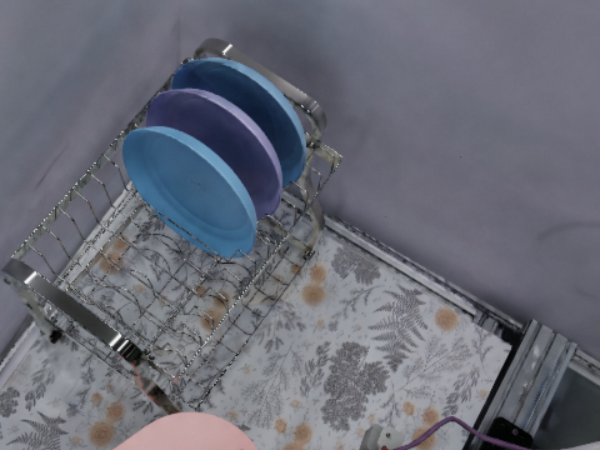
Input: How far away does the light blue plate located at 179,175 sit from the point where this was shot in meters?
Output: 0.89 m.
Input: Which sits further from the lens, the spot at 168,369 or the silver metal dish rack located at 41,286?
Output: The spot at 168,369.
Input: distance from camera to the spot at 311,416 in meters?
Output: 1.20 m.
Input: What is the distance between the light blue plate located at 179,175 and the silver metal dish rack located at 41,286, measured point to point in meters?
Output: 0.22 m.
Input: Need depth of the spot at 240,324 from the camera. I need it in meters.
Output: 1.24 m.
